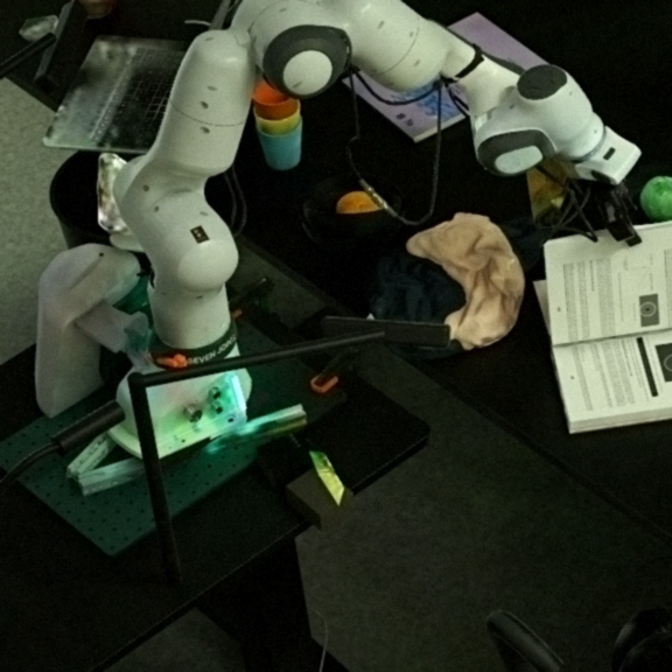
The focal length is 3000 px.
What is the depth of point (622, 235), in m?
4.402
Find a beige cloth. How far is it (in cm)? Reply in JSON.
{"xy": [477, 253], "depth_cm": 464.4}
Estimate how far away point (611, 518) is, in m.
5.331
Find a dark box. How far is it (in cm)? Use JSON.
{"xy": [307, 492], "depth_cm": 429.2}
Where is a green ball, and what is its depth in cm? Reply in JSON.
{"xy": [667, 197], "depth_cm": 474.4}
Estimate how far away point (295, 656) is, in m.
4.879
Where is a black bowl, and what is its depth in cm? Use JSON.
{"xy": [337, 226], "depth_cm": 470.5}
